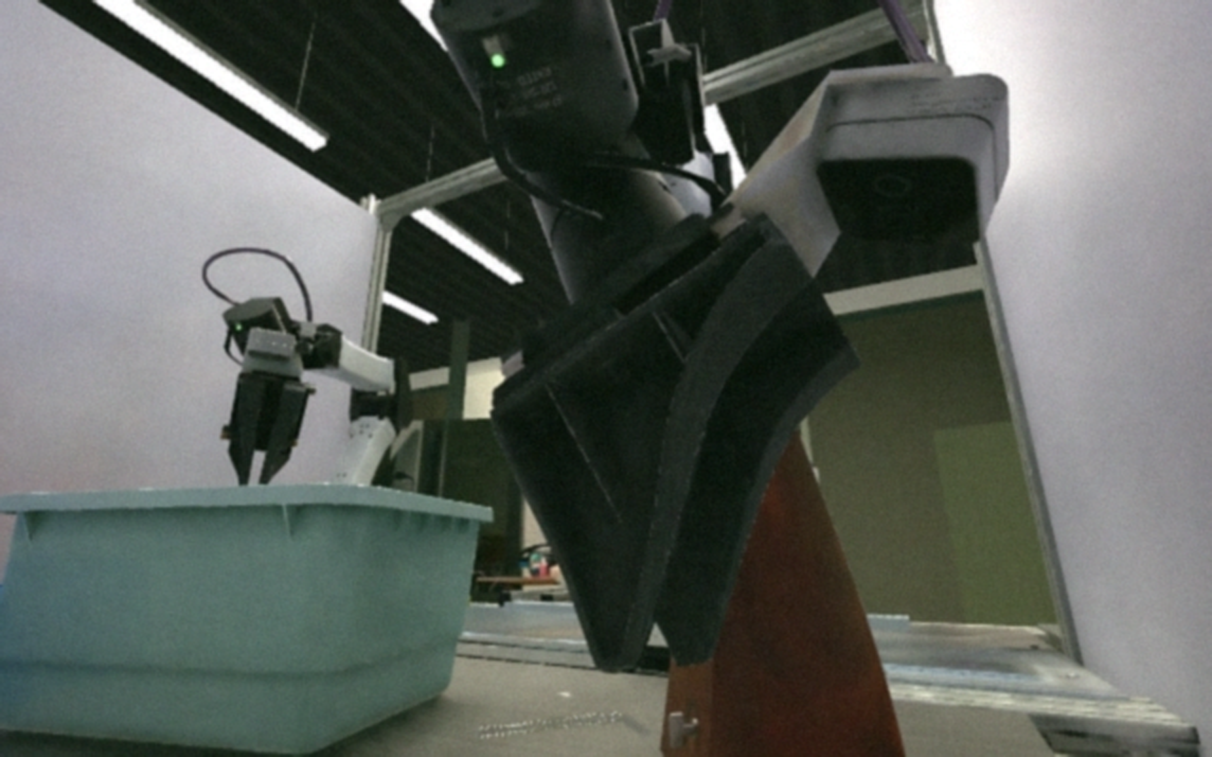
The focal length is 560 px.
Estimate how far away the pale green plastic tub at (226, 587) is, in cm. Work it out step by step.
True span ≈ 14.4 cm
Edge pixels: (246, 486), (246, 751)
Apparent span = 751 - 486 = 265 px
Distance from the camera = focal length × true span / apparent span = 560 × 14.4 / 265 = 30.4 cm
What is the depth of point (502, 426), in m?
0.171
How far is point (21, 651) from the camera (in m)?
0.352
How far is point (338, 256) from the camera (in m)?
1.320
